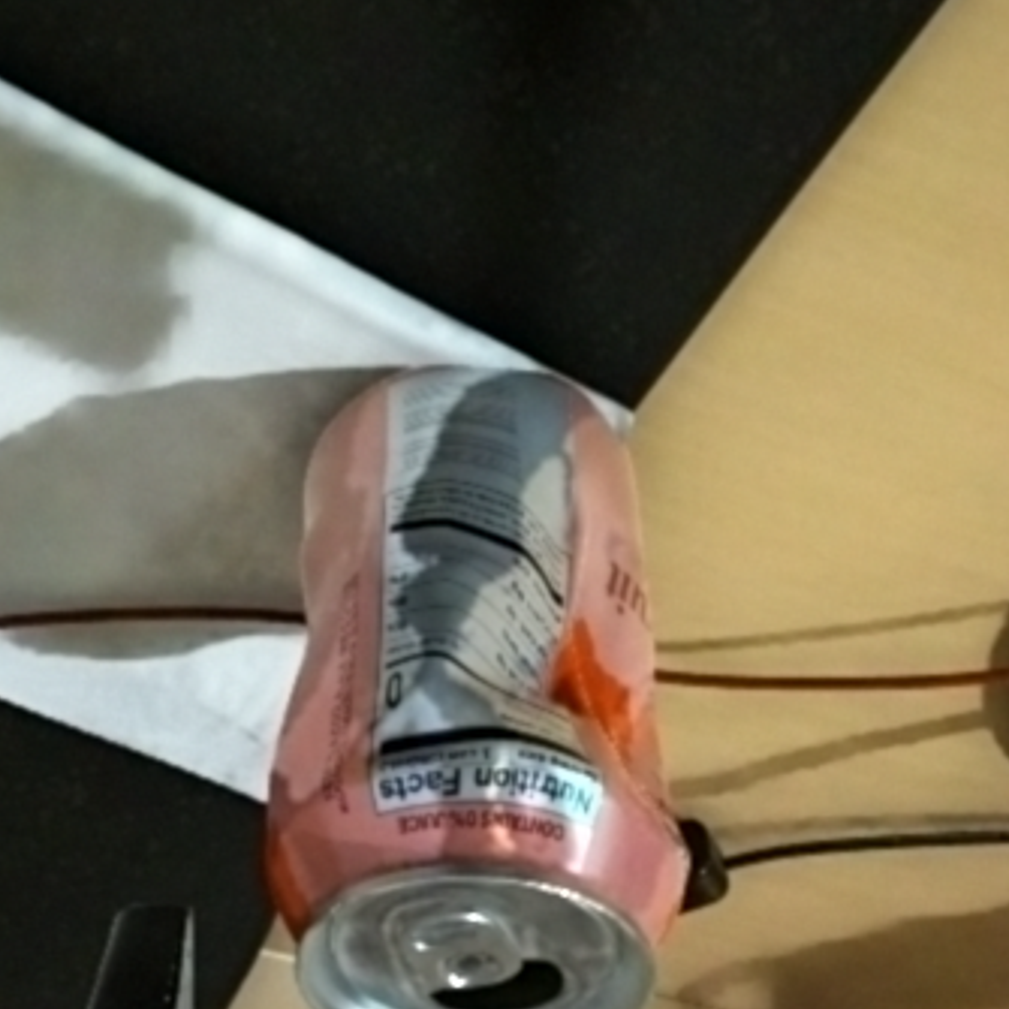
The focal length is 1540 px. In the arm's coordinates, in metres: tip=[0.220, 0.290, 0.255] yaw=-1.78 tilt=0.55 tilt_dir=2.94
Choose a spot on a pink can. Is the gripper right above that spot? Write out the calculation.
Pink can: pixel (519, 877)
Going straight down, the gripper lands at: (511, 208)
Error right in the picture ≈ -0.002 m
Error up in the picture ≈ -0.032 m
Picture right, in the arm's axes = (cos(yaw), sin(yaw)) = (cos(-1.78), sin(-1.78)) = (-0.208, -0.978)
Picture up, in the arm's axes = (-sin(yaw), cos(yaw)) = (0.978, -0.208)
Move = error right × picture right + error up × picture up = -0.002 × (-0.208, -0.978) + (-0.032) × (0.978, -0.208) = (-0.031, 0.009) m
New position = tip + move = (0.220, 0.290) + (-0.031, 0.009) = (0.189, 0.299) m
Length of the move = √((-0.031)² + 0.009²) = 0.032 m
Lined up (within 0.02 m)? 0.032 ≥ 0.02, so no
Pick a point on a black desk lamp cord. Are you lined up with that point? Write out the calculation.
Black desk lamp cord: pixel (790, 850)
Going straight down, the gripper lands at: (511, 208)
Error right in the picture ≈ 0.094 m
Error up in the picture ≈ -0.178 m
Picture right, in the arm's axes = (cos(yaw), sin(yaw)) = (cos(-1.78), sin(-1.78)) = (-0.208, -0.978)
Picture up, in the arm's axes = (-sin(yaw), cos(yaw)) = (0.978, -0.208)
Move = error right × picture right + error up × picture up = 0.094 × (-0.208, -0.978) + (-0.178) × (0.978, -0.208) = (-0.194, -0.055) m
New position = tip + move = (0.220, 0.290) + (-0.194, -0.055) = (0.026, 0.235) m
Length of the move = √((-0.194)² + (-0.055)²) = 0.202 m
Lined up (within 0.02 m)? 0.202 ≥ 0.02, so no
